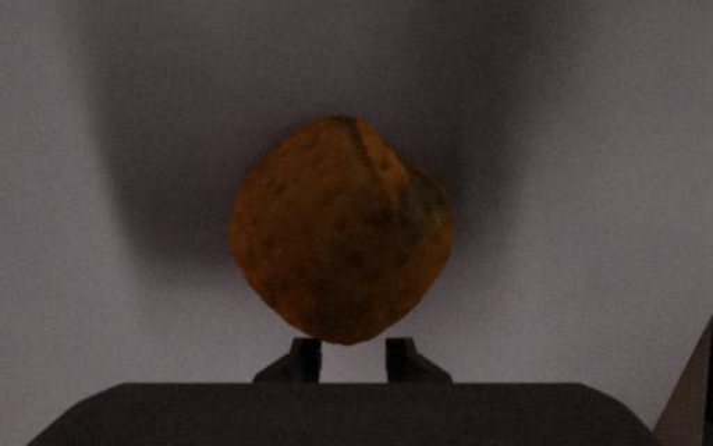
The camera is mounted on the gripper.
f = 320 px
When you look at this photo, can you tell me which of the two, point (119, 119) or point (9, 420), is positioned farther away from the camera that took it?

point (9, 420)

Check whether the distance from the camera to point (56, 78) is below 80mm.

no

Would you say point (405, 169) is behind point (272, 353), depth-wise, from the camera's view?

no

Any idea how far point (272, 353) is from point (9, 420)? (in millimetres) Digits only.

214

